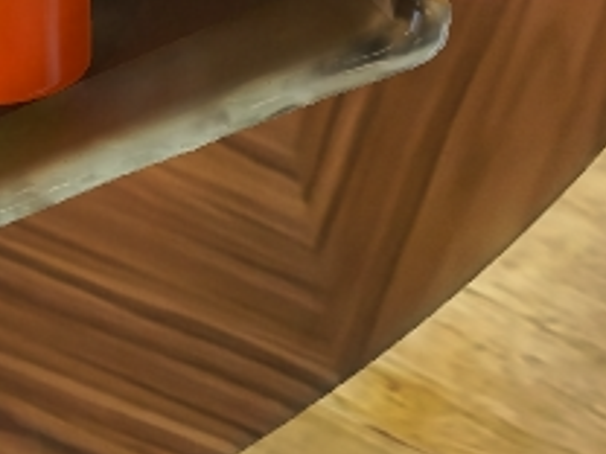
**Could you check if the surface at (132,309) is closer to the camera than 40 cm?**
yes

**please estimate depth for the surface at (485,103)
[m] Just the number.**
0.270

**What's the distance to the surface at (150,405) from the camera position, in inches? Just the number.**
11.3

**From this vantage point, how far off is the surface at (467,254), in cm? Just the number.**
28.5

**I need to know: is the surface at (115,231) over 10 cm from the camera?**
yes

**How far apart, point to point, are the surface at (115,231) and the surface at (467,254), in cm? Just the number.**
7.9

